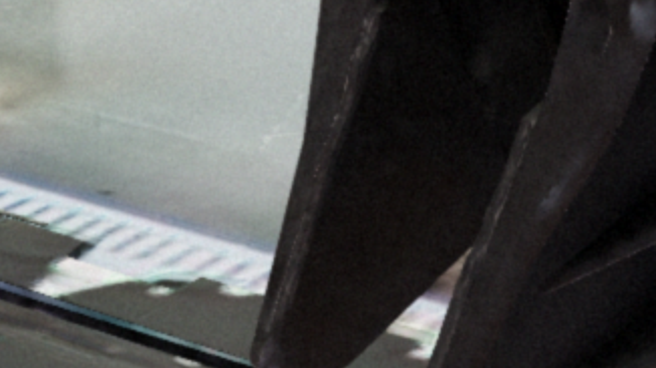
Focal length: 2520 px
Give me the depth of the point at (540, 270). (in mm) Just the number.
395
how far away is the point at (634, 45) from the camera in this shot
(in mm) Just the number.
373
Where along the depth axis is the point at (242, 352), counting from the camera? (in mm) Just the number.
770
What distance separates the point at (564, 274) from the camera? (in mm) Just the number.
396
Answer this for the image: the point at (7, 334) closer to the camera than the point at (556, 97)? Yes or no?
no
